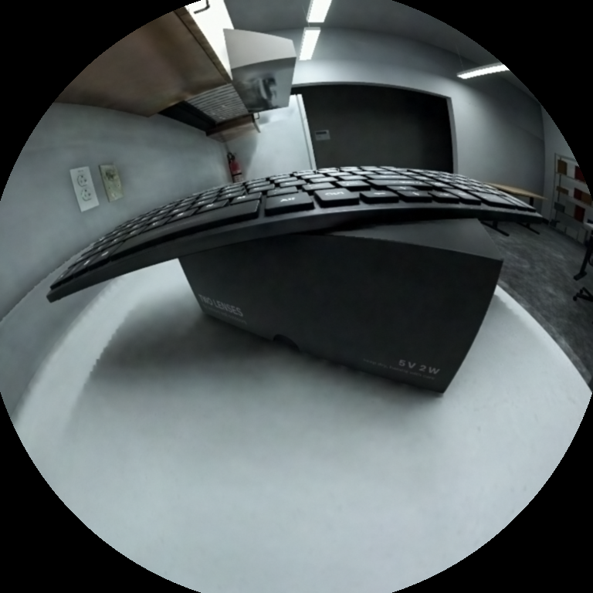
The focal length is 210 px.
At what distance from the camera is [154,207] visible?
583 mm

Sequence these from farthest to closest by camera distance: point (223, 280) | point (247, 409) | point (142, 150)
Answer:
point (142, 150)
point (223, 280)
point (247, 409)

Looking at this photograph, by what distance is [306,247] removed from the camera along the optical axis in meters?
0.083

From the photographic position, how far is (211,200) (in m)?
0.114

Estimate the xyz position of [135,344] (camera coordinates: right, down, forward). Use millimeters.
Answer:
(-156, 47, 164)

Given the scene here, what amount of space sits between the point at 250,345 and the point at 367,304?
91 millimetres

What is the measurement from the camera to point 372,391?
99mm

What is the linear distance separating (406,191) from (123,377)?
23.2 cm

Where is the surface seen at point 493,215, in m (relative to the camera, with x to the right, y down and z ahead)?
(0.104, -0.043, 0.073)

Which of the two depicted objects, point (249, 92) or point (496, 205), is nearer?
point (496, 205)

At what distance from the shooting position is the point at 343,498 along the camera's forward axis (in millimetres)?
58

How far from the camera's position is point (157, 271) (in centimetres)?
32.6

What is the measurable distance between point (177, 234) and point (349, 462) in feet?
0.398

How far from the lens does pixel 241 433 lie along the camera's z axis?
0.091 meters

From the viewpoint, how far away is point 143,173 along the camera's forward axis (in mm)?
507

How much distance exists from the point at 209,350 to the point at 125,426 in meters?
0.087

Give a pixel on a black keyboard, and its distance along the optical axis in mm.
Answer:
(335, 201), 76 mm

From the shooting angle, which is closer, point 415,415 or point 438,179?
point 415,415
